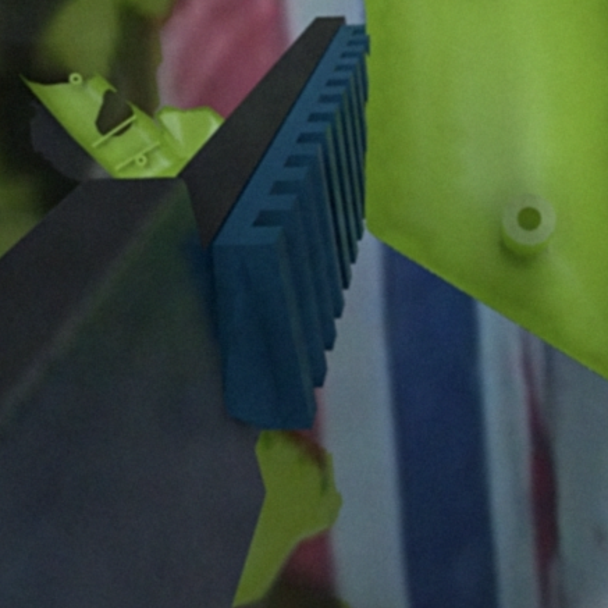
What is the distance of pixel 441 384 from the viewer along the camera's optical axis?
0.504 m

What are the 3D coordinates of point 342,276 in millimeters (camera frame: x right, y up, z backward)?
(4, 3, -65)

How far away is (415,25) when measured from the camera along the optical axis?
0.266 ft

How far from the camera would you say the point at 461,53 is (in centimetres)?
8.1

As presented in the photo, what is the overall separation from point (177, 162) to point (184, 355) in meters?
0.382

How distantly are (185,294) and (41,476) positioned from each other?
0.014m

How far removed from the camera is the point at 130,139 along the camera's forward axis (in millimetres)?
404

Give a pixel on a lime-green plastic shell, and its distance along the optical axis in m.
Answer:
[500,185], 0.078 m

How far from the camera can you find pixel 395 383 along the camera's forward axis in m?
0.493

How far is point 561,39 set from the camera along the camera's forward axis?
3.04 inches

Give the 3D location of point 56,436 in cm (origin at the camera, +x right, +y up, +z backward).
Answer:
(-0.9, -0.5, -3.2)

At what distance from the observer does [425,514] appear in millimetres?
523

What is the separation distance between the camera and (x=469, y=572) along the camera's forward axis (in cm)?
54.6
